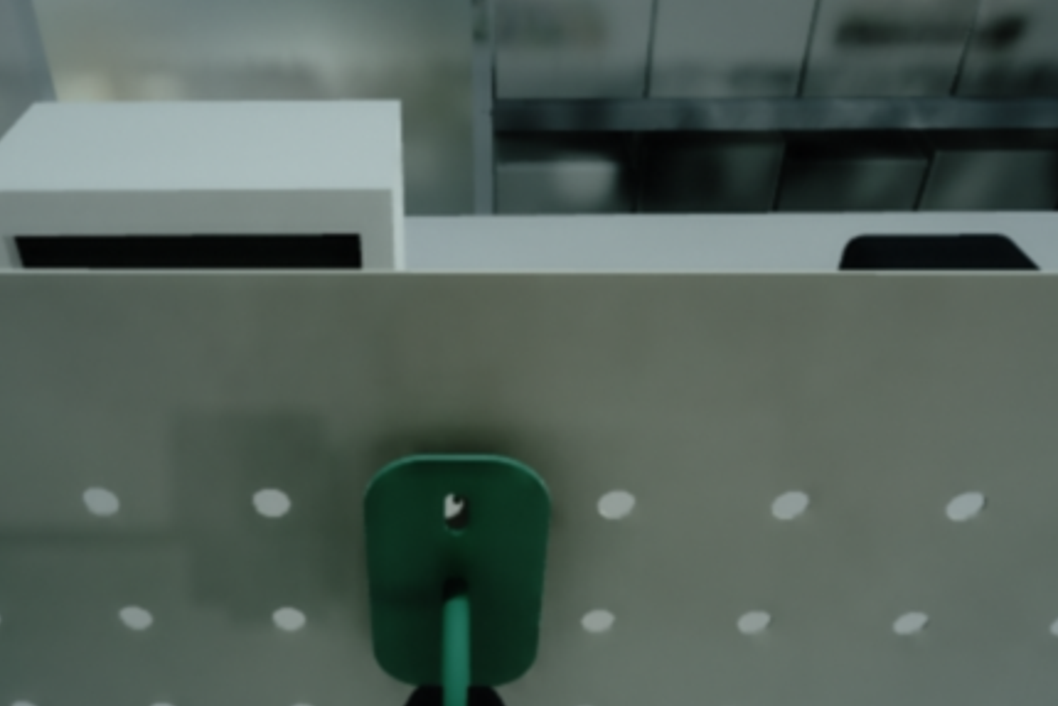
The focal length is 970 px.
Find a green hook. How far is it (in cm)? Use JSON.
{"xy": [453, 621], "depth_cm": 12.7}
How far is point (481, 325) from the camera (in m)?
0.126
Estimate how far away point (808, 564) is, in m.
0.153
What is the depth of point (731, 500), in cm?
14.5
